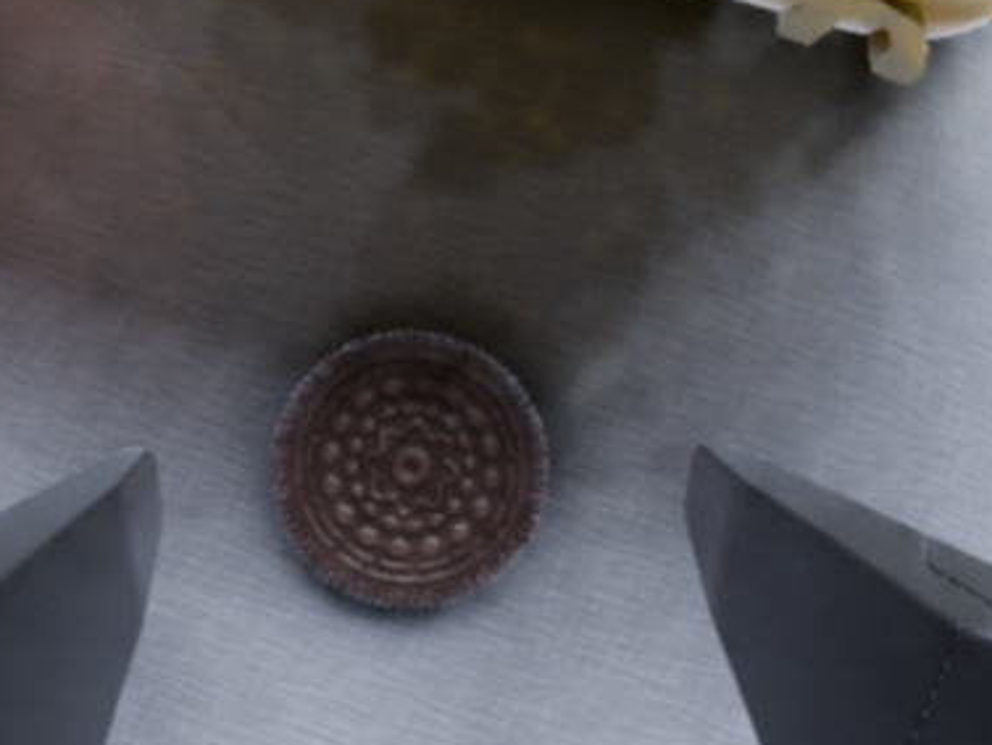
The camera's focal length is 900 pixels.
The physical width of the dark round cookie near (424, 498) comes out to 4.3cm.
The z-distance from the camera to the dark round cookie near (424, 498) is 13.7cm.
